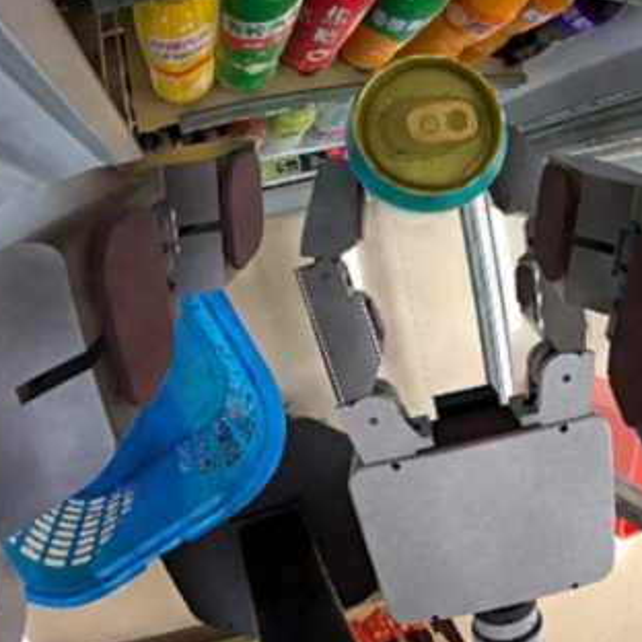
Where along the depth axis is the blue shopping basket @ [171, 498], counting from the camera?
roughly 55.0 cm
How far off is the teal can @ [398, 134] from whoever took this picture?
roughly 17.2 cm
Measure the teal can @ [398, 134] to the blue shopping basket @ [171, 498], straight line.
roughly 51.6 cm
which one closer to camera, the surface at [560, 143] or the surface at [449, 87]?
the surface at [449, 87]
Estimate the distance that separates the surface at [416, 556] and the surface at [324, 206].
roughly 20.7 cm
